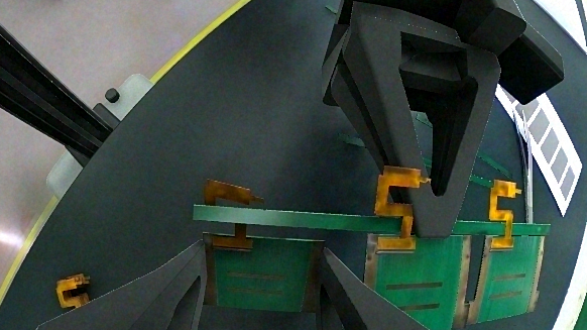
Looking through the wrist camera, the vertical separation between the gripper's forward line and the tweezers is 6 mm up.
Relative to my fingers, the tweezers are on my right.
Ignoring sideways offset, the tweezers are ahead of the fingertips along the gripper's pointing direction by 93 mm.
